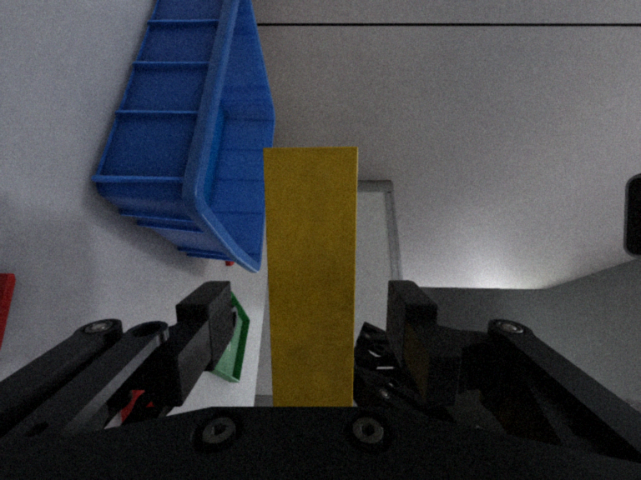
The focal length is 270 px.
For the blue box at <204, 172> and the point at <364, 38>, whose distance to the camera is larger?
The point at <364, 38> is farther.
What's the depth to the point at <532, 66>?
Close to 20.8 inches.
If you measured from the camera, how much farther would the point at <330, 65> be than the point at <232, 117>?
The point at <330, 65> is farther by 5.8 inches.
What's the distance to the point at <371, 7> from the camera position?
The camera is 17.6 inches from the point at <371, 7>.
Of the point at <37, 144> and the point at <242, 287>, which lies nearer to the camera?
The point at <37, 144>, by the look of it.
Can you estimate how far the blue box at <204, 172> is from the point at <532, 66>?
26.3 inches or so.
What is the distance between the point at <371, 7> and the point at <232, 117>, measured point to point?
11.8 inches
